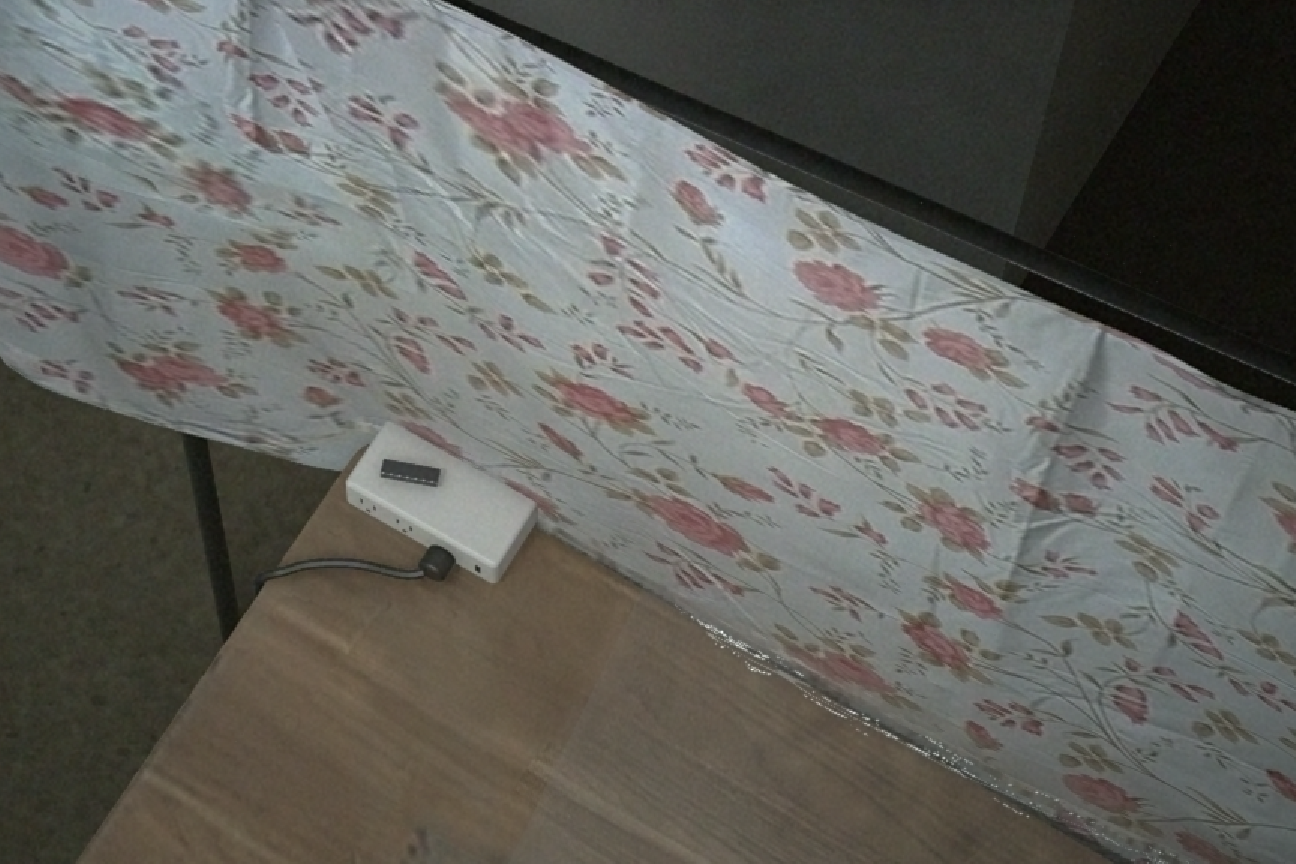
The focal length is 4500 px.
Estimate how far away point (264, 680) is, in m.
3.492
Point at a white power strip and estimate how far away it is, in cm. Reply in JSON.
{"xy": [441, 513], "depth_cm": 350.0}
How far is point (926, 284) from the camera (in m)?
2.758
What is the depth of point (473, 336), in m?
3.222
